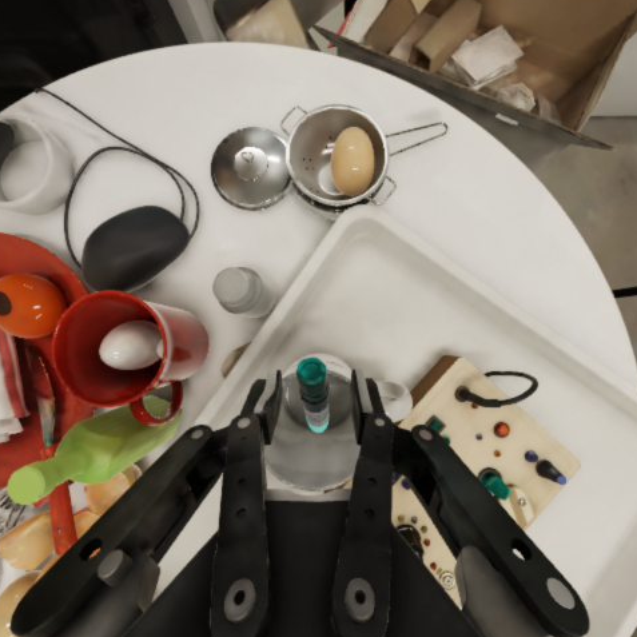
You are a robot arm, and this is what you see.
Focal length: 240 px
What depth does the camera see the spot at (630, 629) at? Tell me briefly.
About 21.0 cm.

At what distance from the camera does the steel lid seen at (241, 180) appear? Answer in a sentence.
It's about 26.6 cm away.

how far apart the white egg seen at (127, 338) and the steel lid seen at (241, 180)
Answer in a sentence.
They're about 19.0 cm apart.

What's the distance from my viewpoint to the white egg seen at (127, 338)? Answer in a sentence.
It's 21.5 cm away.

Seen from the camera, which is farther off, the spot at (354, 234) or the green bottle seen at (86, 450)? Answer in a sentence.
The spot at (354, 234) is the more distant one.

